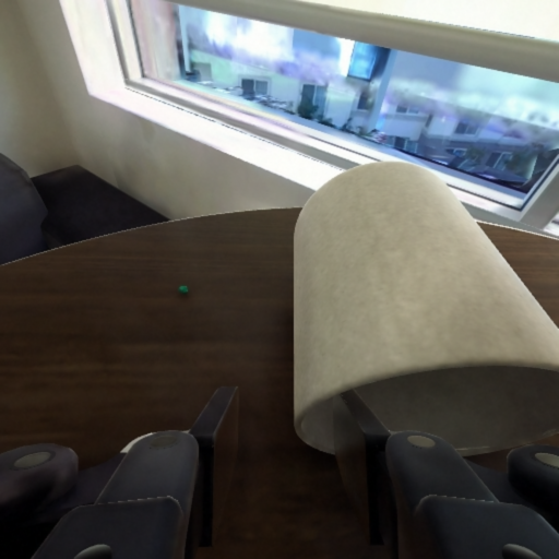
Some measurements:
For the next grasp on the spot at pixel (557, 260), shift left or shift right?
right
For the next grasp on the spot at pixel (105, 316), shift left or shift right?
left
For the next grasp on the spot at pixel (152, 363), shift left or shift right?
left
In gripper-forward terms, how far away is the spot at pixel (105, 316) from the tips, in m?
0.052 m
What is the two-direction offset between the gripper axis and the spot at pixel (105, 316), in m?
left: 0.091 m, up: 0.031 m
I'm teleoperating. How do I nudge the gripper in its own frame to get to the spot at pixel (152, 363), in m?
left: 0.060 m, up: 0.011 m, forward: 0.039 m
